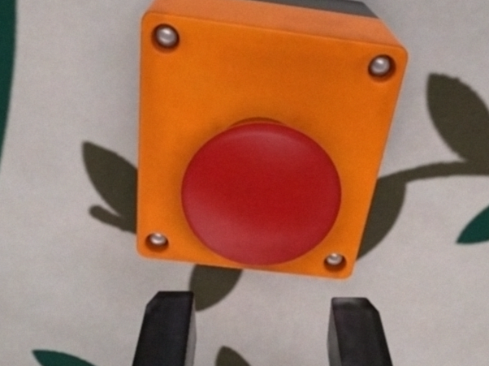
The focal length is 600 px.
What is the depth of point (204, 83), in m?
0.163
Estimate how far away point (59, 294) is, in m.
0.282
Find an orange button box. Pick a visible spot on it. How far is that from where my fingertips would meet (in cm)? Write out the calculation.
Where the fingertips would meet: at (258, 309), depth ≈ 14.7 cm
Orange button box: at (309, 139), depth ≈ 14.9 cm
Forward = object depth − fingertip depth = 14.9 − 14.7 = 0.2 cm
Right of the fingertips ≈ 1.3 cm
Down from the fingertips ≈ -4.2 cm
Straight-line distance = √(forward² + right² + down²) = √(0.2² + 1.3² + (-4.2)²) = 4.4 cm
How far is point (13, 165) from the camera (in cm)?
24.5
